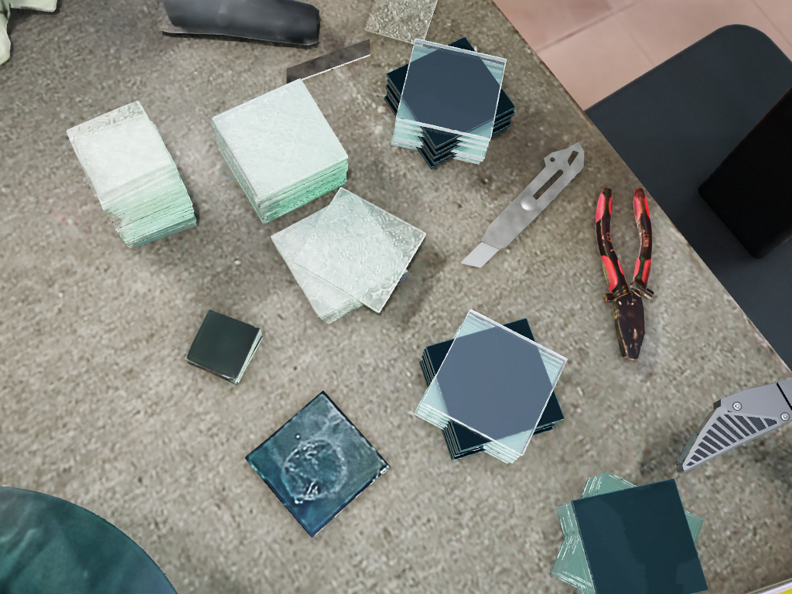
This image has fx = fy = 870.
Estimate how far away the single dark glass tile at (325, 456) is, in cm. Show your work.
Physical size ≈ 9.0 cm
Edge pixels: (277, 498), (357, 429)
Size in pixels = √((357 − 277)² + (498 − 429)²) = 106 px
Depth = focal length × physical size / size in pixels = 870 × 9.0 / 106 = 73.9 cm
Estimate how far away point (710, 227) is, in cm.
136.5
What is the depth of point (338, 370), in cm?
78.7
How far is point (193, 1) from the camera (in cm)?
86.2
